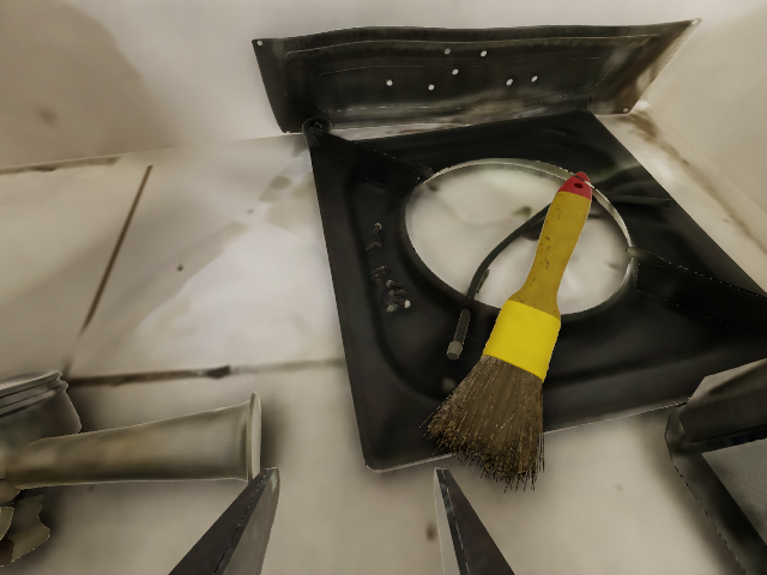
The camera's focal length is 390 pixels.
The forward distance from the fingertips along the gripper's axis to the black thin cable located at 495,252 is 14.7 centimeters.
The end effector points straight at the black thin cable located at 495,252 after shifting 6.7 centimeters right and 1.5 centimeters up.
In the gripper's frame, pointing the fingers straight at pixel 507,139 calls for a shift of 9.3 centimeters right and 7.8 centimeters up.
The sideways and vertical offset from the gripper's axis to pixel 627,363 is 11.8 centimeters right and 2.7 centimeters down.
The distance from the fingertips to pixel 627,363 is 15.5 centimeters.
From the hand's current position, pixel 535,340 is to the right.
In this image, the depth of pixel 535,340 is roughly 16.8 centimeters.
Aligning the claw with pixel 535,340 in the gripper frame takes 7.1 centimeters right and 1.2 centimeters down.
